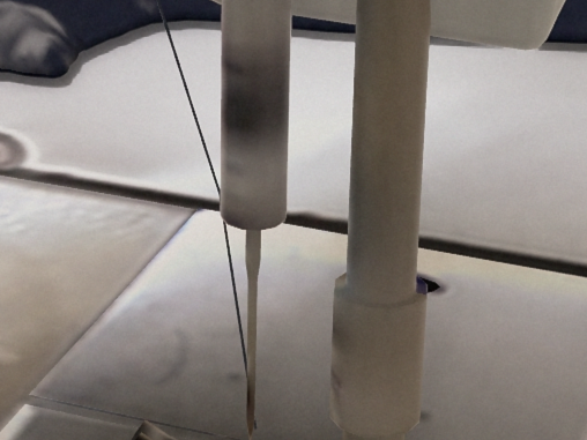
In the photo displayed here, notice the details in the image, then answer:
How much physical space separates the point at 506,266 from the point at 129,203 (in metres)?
0.054

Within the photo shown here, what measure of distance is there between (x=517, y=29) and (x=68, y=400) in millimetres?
78

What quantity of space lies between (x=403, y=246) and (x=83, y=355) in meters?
0.061

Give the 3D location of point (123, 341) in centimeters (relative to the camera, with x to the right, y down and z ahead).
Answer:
(-2.1, 1.5, 24.9)

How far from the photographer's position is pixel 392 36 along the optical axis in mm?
187

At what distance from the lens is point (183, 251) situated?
0.888 feet

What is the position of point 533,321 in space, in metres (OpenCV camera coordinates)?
(0.030, 0.013, 0.255)

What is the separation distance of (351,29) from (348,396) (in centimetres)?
14.6

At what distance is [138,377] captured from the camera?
0.241 metres

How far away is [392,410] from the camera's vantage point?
20.4cm

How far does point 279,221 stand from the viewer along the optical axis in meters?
0.202

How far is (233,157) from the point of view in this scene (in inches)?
7.82

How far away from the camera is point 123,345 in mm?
248

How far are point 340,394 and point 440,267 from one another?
0.216 ft

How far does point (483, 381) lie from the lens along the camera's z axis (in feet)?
0.794

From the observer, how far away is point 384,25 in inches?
7.36

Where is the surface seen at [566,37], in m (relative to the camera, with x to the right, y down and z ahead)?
(0.045, -0.030, 0.339)
